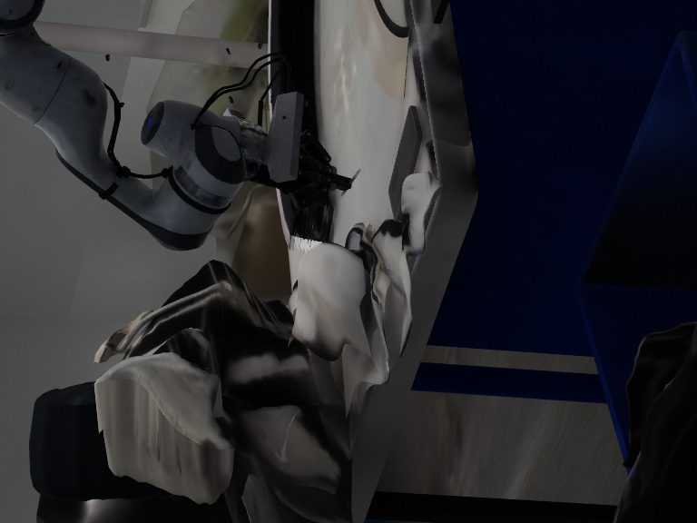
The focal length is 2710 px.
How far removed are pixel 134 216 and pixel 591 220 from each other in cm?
83.7

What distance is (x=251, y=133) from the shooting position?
3966 mm

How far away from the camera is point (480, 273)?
174.71 inches

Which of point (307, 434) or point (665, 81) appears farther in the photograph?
point (307, 434)

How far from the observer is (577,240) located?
4.395 meters

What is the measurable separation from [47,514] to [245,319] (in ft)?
1.532

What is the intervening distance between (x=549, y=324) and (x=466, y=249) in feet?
0.832

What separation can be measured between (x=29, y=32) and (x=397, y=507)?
1.216 metres

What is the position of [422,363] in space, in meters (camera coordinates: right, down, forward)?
(0.131, 0.181, 4.802)

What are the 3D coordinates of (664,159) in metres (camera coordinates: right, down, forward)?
(0.471, -0.152, 4.029)

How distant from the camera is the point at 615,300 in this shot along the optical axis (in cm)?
423.4

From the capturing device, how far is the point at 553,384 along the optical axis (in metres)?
4.838

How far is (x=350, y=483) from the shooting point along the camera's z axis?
4.172 metres

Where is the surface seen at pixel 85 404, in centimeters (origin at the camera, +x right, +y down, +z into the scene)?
(-40.6, 22.1, 418.6)

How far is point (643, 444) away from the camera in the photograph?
11.734 feet

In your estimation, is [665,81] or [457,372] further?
[457,372]

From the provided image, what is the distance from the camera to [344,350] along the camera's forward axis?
4256 mm

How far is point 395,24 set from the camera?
4.167 m

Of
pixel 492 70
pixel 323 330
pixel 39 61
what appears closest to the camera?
pixel 39 61

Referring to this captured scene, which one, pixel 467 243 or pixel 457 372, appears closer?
pixel 467 243

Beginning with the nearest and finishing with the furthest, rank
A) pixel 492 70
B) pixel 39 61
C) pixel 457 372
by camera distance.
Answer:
pixel 39 61, pixel 492 70, pixel 457 372

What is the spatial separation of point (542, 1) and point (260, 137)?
29.89 inches

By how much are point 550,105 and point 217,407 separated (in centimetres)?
74.8
